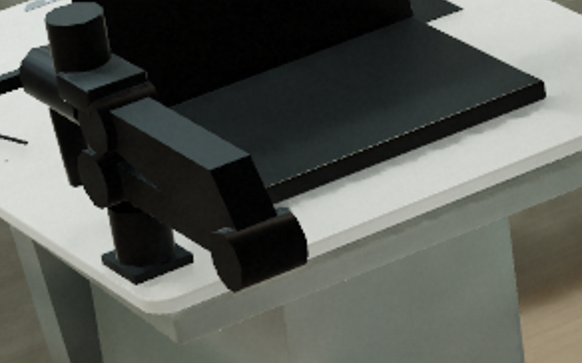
Prompt: depth from camera for point column 112, row 140
(Unit: m)
Response: 4.11 m, roughly.

Prompt: I want the one farther from the camera, point column 240, row 308 or point column 20, row 330.
Response: Point column 20, row 330 sits farther back.

Prompt: Which is further into the scene, point column 419, row 40 or point column 513, row 232?
Response: My answer is point column 513, row 232.

Prompt: please estimate depth for point column 427, row 56
(Unit: m)
Response: Maybe 4.51 m.

Prompt: How far is point column 38, row 252 from where the picture was taken in m?
Response: The camera is 4.75 m from point column 38, row 252.

Prompt: How far is it from point column 20, row 330 over to point column 240, row 308 in m?
Response: It comes to 1.58 m.

